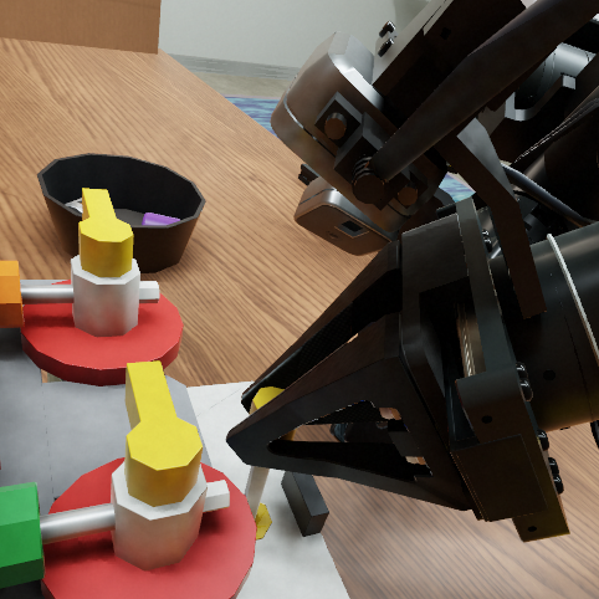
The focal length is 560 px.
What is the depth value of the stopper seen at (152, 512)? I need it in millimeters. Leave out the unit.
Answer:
123
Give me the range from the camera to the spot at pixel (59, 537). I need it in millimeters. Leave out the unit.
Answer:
125
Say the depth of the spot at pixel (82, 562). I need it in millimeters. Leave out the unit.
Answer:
132
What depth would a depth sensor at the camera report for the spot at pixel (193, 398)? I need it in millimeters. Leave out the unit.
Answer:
293
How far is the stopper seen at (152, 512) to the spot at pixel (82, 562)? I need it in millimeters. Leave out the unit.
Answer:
26
